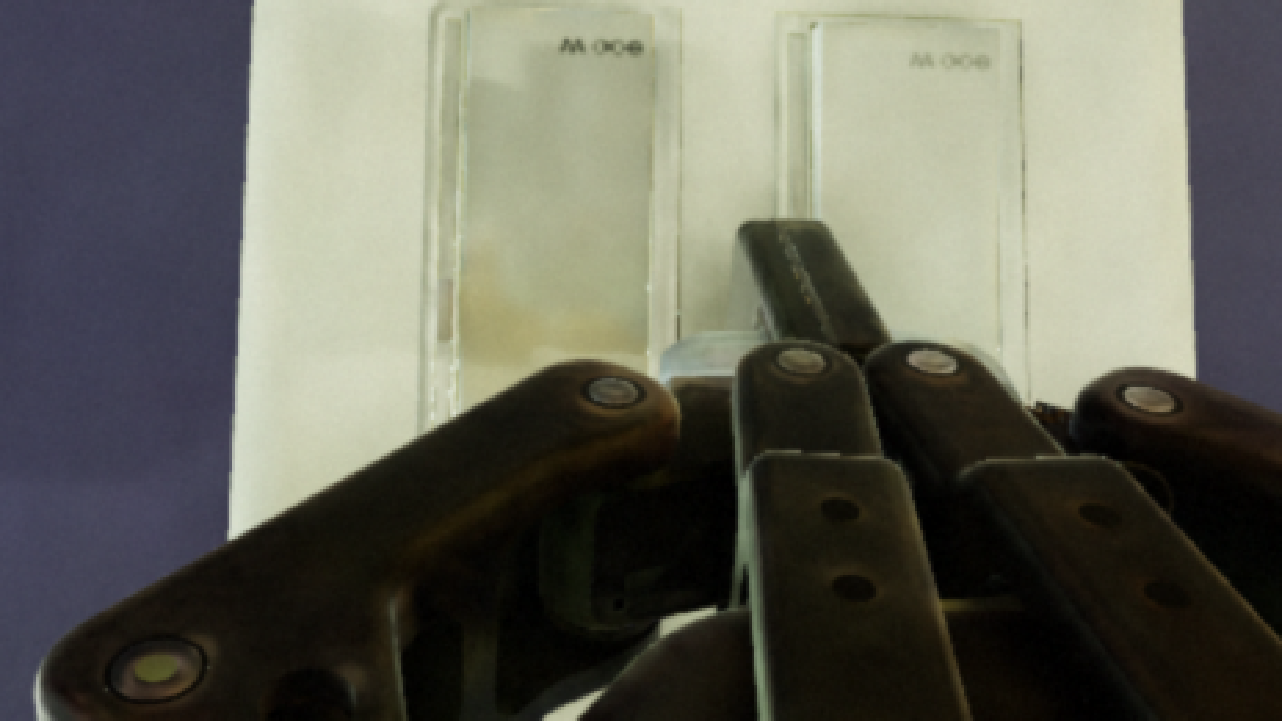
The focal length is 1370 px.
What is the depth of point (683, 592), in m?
0.125
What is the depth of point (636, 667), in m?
0.093
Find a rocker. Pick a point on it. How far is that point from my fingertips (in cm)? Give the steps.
Where the fingertips would meet: pixel (772, 291), depth: about 17.3 cm
Rocker: pixel (592, 87), depth: about 17.8 cm
Forward = object depth - fingertip depth = 17.8 - 17.3 = 0.5 cm
Right of the fingertips: about -2.2 cm
Down from the fingertips: about -2.6 cm
Distance = sqrt(forward^2 + right^2 + down^2) = sqrt(0.5^2 + (-2.2)^2 + (-2.6)^2) = 3.4 cm
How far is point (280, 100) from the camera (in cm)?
18.0
